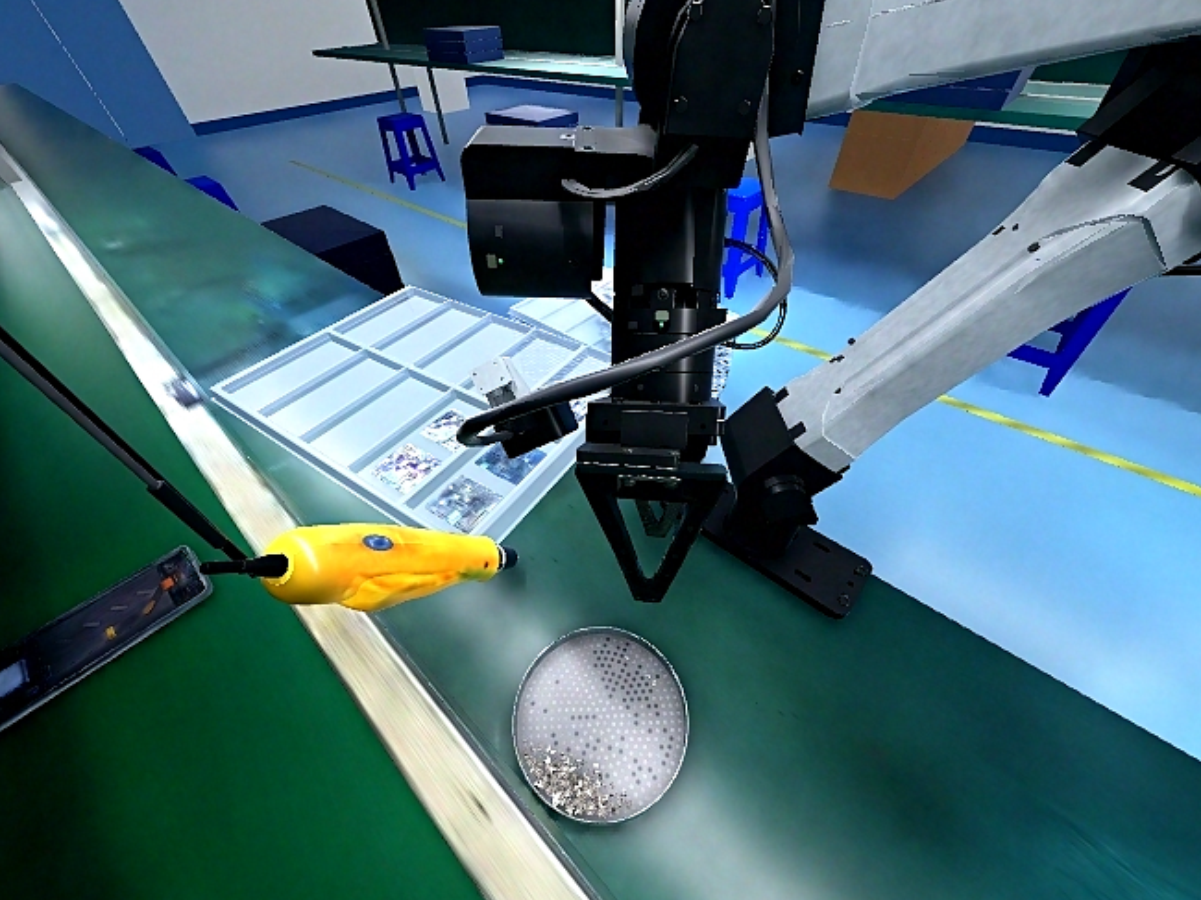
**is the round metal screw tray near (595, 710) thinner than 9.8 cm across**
Nope.

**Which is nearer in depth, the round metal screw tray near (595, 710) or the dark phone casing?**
round metal screw tray

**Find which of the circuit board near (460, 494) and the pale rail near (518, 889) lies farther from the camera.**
circuit board

